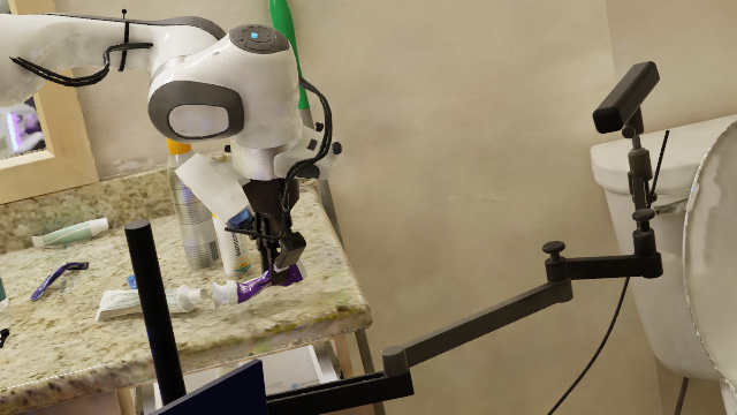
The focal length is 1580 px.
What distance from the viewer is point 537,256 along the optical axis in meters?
2.64

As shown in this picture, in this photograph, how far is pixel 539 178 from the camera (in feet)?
8.54

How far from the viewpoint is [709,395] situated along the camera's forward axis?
277.7 centimetres

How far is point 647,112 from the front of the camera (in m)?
2.60

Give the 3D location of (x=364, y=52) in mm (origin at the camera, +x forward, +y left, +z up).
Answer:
(2492, 6, 244)

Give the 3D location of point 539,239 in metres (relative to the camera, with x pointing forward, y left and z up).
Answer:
(2.635, -0.285, -0.053)

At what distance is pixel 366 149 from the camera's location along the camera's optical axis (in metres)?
2.54

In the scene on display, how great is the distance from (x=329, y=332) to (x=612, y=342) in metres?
0.85

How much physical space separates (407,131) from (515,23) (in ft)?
0.80

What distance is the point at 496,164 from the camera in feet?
8.48

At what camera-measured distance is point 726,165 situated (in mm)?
2383

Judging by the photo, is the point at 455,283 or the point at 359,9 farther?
the point at 455,283

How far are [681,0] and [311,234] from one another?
74.7 centimetres

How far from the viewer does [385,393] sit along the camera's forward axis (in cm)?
157.5

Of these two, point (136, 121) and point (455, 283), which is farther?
point (455, 283)

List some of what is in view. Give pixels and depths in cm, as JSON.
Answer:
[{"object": "green tube", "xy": [103, 224], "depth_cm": 245.7}, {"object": "white toothpaste tube", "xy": [113, 306], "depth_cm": 210.4}, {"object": "purple razor", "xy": [77, 264], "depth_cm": 231.9}]

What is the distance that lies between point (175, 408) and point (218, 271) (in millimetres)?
956

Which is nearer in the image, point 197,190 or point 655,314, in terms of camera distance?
point 197,190
